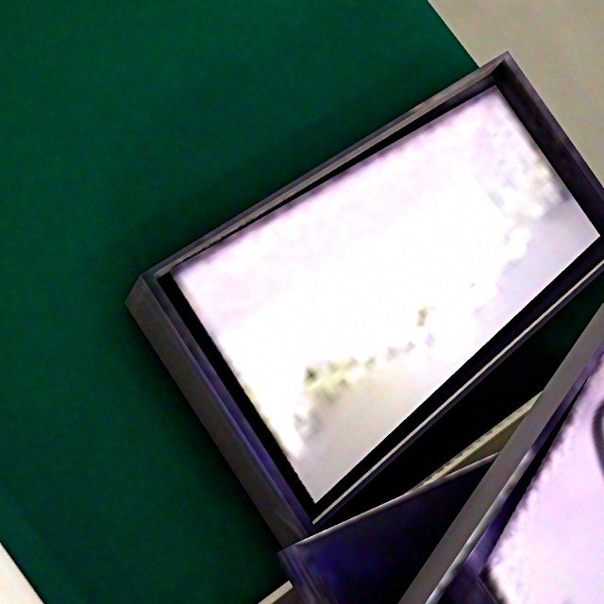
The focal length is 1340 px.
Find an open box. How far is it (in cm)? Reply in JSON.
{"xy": [310, 352], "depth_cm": 46.2}
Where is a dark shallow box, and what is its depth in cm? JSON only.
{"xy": [398, 535], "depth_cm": 41.5}
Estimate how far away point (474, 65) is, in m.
0.551
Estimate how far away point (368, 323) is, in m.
0.473
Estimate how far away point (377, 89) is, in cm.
53.3
